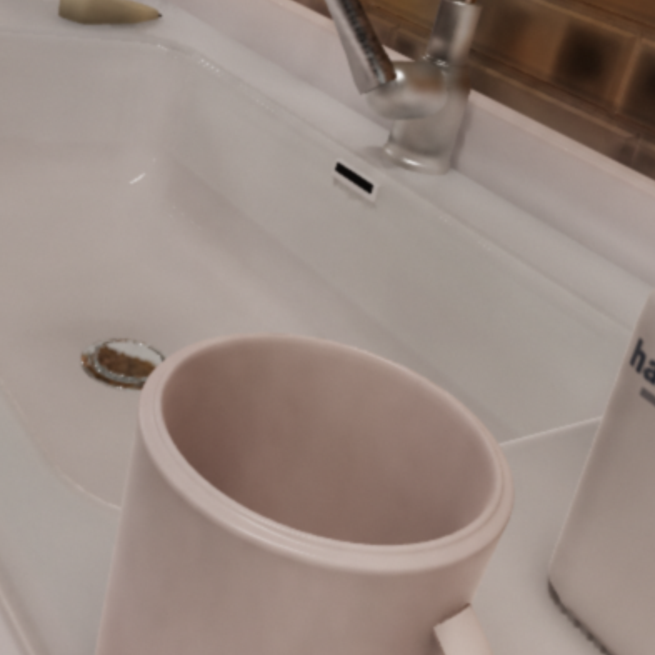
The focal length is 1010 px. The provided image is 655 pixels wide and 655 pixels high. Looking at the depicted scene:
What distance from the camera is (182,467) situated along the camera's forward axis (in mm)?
196

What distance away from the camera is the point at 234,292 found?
777 millimetres

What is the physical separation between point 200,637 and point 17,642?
0.061 m

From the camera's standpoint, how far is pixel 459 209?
2.155 ft

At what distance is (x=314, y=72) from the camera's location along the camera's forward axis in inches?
33.26

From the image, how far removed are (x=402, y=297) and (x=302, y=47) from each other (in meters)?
0.296

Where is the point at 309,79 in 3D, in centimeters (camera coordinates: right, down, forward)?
(-1.6, -21.4, 85.1)

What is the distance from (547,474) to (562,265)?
23.6 centimetres

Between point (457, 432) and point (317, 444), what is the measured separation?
4.2 centimetres

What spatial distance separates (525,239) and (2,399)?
37.9 centimetres

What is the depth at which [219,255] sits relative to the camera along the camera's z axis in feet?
2.648

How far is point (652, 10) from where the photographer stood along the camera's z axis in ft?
2.059

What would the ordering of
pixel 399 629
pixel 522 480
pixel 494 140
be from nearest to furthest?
pixel 399 629
pixel 522 480
pixel 494 140

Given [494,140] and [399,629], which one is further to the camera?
[494,140]

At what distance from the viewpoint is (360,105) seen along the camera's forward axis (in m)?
0.804

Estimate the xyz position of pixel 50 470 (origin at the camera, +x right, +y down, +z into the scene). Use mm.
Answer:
(-89, 46, 329)

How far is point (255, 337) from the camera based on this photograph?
247 mm

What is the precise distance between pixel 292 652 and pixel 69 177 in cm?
71.3

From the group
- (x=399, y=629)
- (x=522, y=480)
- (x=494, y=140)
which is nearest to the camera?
(x=399, y=629)

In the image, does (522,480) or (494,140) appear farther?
(494,140)

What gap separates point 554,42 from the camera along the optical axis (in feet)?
2.260

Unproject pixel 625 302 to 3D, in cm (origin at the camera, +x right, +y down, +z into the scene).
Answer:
(17.2, -1.5, 58.4)
